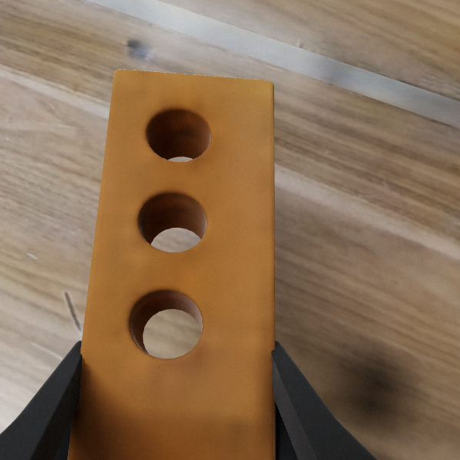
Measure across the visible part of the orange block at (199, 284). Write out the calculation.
True size ≈ 5.0 cm
Edge pixels: (90, 277), (274, 289)
Size in pixels = √((274 - 90)² + (289 - 277)²) = 184 px
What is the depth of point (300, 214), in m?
0.243
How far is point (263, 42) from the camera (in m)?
0.278
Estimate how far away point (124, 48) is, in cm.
27.8
